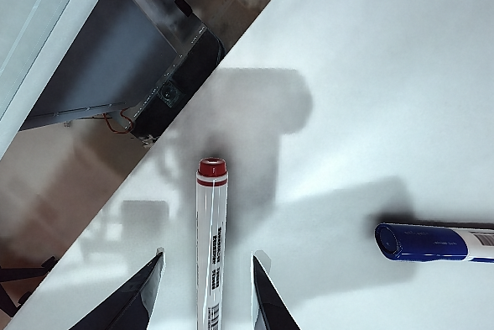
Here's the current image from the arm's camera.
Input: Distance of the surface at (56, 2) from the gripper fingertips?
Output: approximately 6.2 inches
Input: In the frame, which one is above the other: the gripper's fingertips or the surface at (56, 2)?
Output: the surface at (56, 2)
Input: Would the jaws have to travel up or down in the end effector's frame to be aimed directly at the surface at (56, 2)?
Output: up
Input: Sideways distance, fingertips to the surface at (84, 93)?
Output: 11.6 inches to the left
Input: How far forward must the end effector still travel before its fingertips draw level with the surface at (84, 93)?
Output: approximately 11.7 inches
